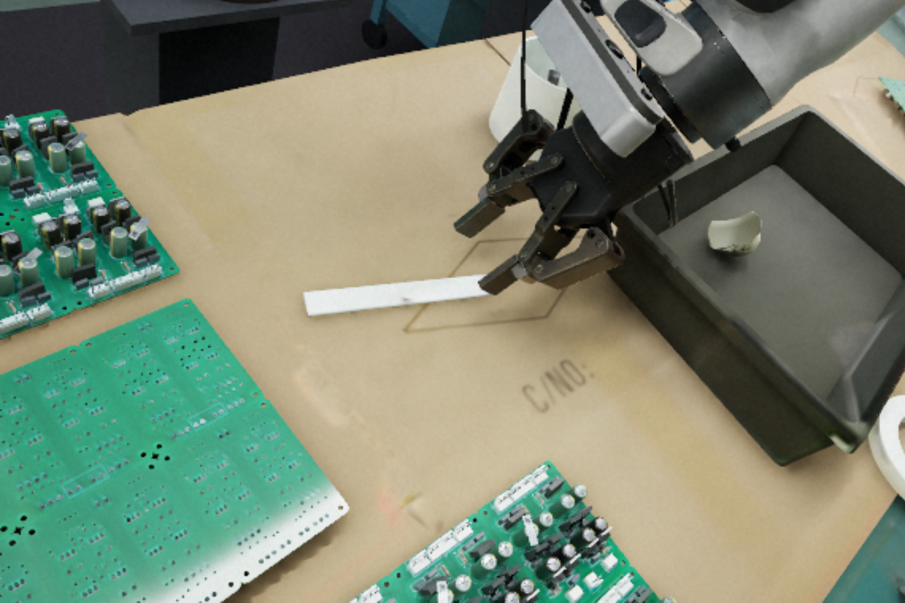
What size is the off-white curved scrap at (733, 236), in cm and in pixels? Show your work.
Physical span ≈ 5.3 cm
Edge pixels: (708, 243), (760, 230)
Apparent span = √((760 - 708)² + (243 - 230)²) = 54 px
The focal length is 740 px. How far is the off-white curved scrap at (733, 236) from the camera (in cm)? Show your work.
Distance = focal length · physical span / apparent span = 740 · 5.3 / 54 = 72.6 cm
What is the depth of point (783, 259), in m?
0.761
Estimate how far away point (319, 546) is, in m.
0.431
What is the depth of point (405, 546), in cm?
44.8
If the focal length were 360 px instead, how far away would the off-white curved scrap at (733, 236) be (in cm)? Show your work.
Distance = focal length · physical span / apparent span = 360 · 5.3 / 54 = 35.3 cm
